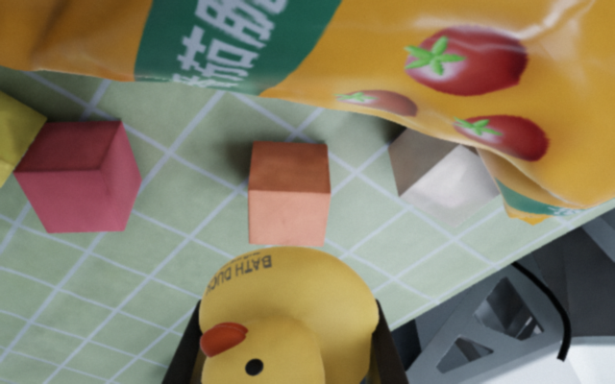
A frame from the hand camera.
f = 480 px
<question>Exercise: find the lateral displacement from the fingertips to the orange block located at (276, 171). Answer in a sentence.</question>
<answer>That's 9 mm to the left.</answer>
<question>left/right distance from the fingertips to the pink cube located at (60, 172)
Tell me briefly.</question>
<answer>Looks like 94 mm to the left.</answer>
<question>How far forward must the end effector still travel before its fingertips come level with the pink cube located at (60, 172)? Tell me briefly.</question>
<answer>72 mm forward.</answer>
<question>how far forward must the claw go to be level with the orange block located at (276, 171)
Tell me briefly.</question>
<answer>87 mm more.</answer>
